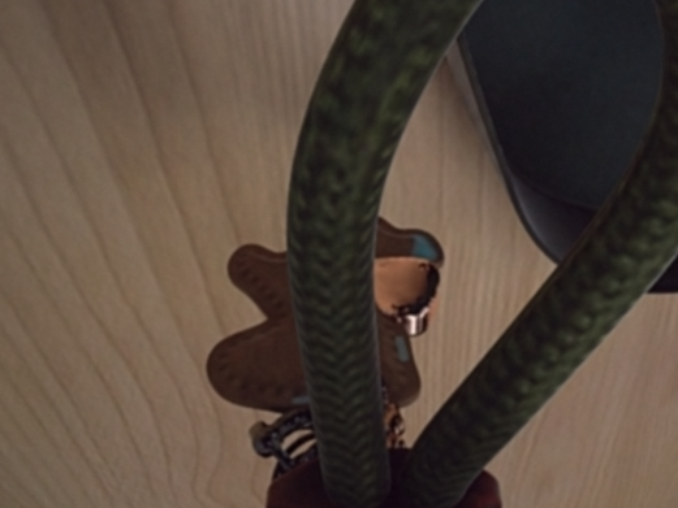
### How far back from the lens is the surface at (69, 317)? (Unit: centimetres) Tell me briefly.
Roughly 22.2 cm.

### Quick one: depth of the surface at (103, 168)? (Unit: centimetres) Answer in a sentence.
I'd say 18.9 cm.

### At what distance from the camera does the surface at (513, 255) appear? (Unit: centimetres) Tell me briefly.
Depth: 25.0 cm.

